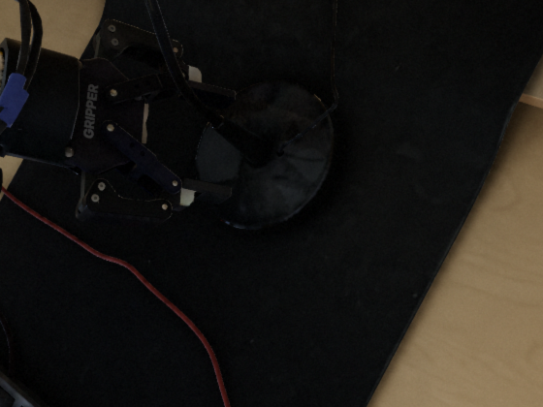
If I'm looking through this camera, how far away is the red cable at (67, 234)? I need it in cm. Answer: 75.2 centimeters
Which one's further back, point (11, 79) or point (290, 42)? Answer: Point (290, 42)
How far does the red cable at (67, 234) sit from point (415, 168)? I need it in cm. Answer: 30.7 centimeters
